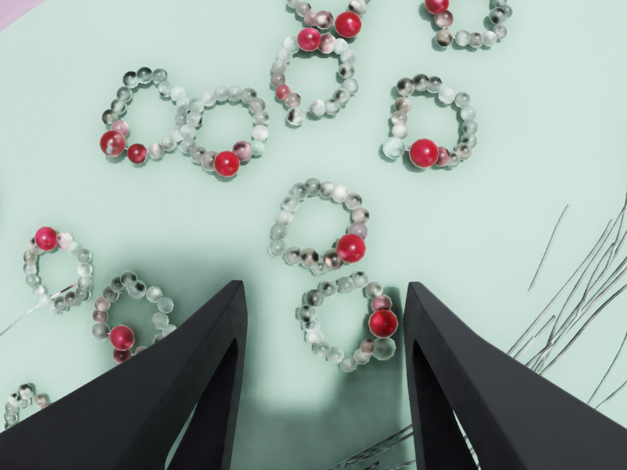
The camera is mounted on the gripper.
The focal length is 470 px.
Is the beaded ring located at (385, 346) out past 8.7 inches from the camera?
No

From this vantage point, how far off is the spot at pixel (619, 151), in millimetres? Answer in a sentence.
From where the picture was taken, the spot at pixel (619, 151) is about 126 millimetres away.

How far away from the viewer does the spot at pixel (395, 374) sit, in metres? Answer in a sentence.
Seen from the camera, the spot at pixel (395, 374) lies at a depth of 0.130 metres.

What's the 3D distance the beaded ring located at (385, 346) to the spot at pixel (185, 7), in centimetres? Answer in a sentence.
The estimated distance from the spot at pixel (185, 7) to the beaded ring located at (385, 346) is 11.6 centimetres.

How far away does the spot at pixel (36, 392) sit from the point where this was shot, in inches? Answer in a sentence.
From the lens, the spot at pixel (36, 392) is about 5.3 inches away.

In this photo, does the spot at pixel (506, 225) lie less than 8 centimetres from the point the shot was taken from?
No

